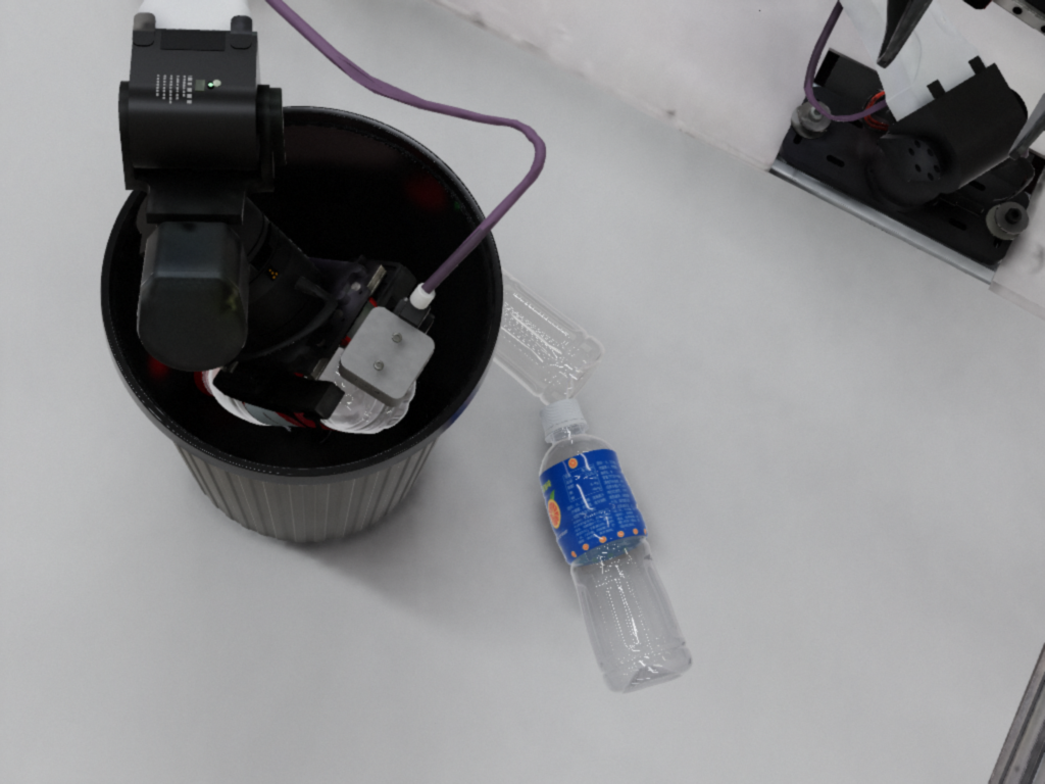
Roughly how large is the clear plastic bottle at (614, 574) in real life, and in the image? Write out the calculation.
Physical size ≈ 20.0 cm
Edges: (561, 422), (653, 685)
Size in the image = √((653 − 561)² + (685 − 422)²) = 279 px
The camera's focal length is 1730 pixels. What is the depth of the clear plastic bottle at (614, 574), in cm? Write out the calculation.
Distance from the camera = focal length × physical size ÷ size in the image = 1730 × 20.0 ÷ 279 = 124.0 cm
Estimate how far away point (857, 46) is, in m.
1.434
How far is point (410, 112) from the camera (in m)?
1.370
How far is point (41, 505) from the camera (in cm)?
123.9
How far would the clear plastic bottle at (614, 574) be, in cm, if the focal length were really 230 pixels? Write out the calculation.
Distance from the camera = focal length × physical size ÷ size in the image = 230 × 20.0 ÷ 279 = 16.5 cm
